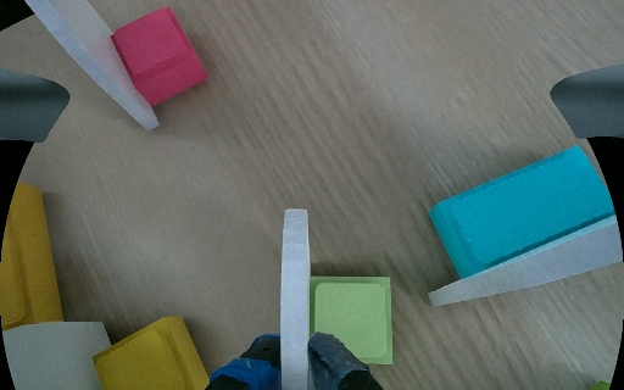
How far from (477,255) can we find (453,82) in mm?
90

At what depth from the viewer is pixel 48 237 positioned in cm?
19.9

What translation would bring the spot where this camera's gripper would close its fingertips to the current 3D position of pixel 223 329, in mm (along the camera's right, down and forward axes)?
(-34, 16, 58)

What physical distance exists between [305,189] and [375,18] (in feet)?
0.318

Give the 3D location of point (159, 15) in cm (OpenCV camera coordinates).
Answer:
(-7.1, -8.3, 19.9)

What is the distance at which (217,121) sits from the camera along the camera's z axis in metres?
0.211

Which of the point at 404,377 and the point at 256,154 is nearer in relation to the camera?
the point at 404,377

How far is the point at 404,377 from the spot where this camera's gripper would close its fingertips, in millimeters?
73

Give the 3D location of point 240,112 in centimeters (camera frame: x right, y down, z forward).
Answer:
(-3.5, -4.0, 21.1)

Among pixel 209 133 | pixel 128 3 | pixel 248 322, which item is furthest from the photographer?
pixel 128 3

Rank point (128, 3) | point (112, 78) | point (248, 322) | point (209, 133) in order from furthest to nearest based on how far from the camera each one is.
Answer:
1. point (128, 3)
2. point (209, 133)
3. point (248, 322)
4. point (112, 78)

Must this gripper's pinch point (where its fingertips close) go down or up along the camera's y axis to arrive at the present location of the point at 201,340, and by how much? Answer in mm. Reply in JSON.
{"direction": "down", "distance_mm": 21}

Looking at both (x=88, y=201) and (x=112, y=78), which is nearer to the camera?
(x=112, y=78)

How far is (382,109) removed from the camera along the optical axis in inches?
8.17

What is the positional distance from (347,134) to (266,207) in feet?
0.171

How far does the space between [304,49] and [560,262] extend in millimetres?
170

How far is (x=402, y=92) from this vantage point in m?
0.209

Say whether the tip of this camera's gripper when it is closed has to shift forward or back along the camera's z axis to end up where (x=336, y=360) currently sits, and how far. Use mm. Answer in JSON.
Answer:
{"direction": "back", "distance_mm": 28}

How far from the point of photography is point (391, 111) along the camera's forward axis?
207 mm

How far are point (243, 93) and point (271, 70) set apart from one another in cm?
1.9

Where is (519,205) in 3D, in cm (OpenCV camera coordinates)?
(8.1, 0.4, 16.8)

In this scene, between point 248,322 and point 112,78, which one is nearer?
point 112,78

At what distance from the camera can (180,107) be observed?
0.700 feet

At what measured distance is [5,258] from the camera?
173 mm

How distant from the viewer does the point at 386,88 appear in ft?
0.689

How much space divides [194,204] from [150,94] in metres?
0.057

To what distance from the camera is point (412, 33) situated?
8.54 inches
